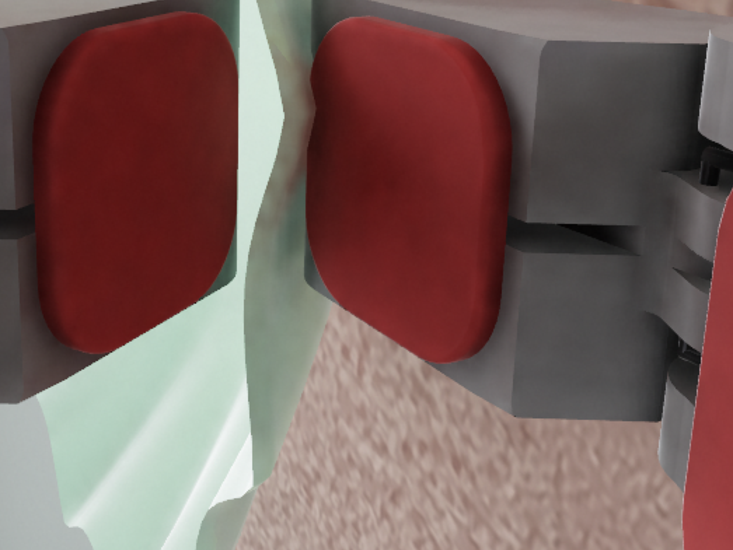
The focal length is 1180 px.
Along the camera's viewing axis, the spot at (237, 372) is 21.6 centimetres out.
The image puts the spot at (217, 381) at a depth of 22.1 centimetres.
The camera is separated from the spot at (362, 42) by 11.4 centimetres.
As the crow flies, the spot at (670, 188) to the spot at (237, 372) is 12.9 centimetres.
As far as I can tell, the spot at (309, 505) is 33.8 centimetres from the camera.
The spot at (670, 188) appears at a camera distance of 10.0 centimetres.
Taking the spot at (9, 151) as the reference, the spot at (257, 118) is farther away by 11.1 centimetres.
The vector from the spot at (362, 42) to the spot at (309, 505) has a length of 24.1 centimetres.
